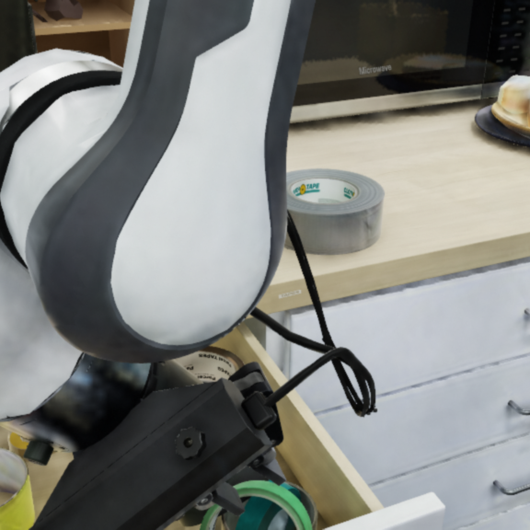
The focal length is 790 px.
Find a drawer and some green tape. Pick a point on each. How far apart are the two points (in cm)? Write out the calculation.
Drawer: at (498, 478), depth ~ 113.5 cm
Green tape: at (267, 491), depth ~ 63.2 cm
Difference in the image plane ~ 34.1 cm
Depth difference = 113.5 - 63.2 = 50.3 cm
Straight-line distance = sqrt(difference in the image plane**2 + depth difference**2) = sqrt(34.1**2 + 50.3**2) = 60.8 cm
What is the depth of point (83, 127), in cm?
30.0
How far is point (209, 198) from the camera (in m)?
0.281
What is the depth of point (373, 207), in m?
0.869
